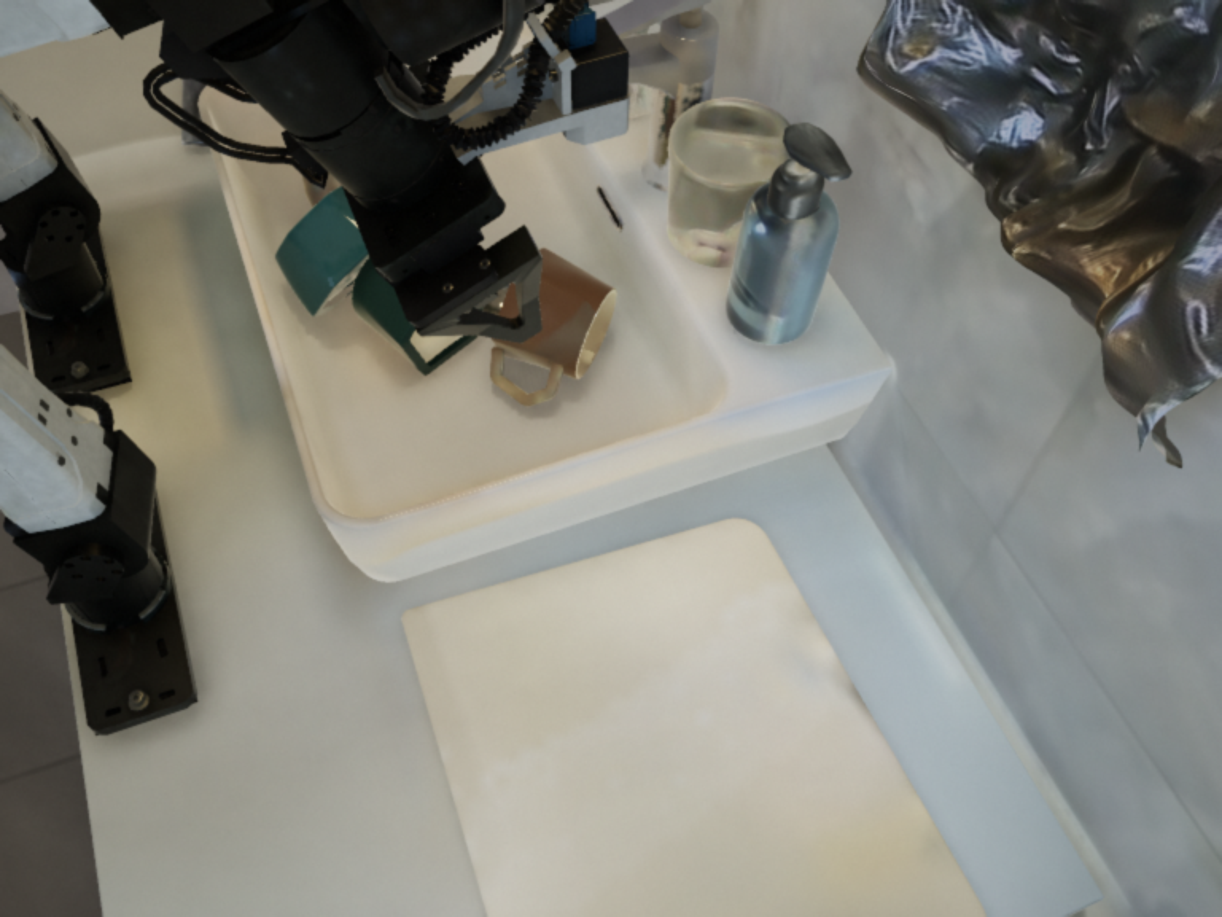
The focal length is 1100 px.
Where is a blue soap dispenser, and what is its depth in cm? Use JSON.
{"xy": [799, 257], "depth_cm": 73.4}
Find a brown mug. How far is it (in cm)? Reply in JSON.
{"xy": [583, 301], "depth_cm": 84.3}
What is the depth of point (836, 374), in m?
0.802
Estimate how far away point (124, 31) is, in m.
0.395
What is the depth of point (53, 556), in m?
0.672
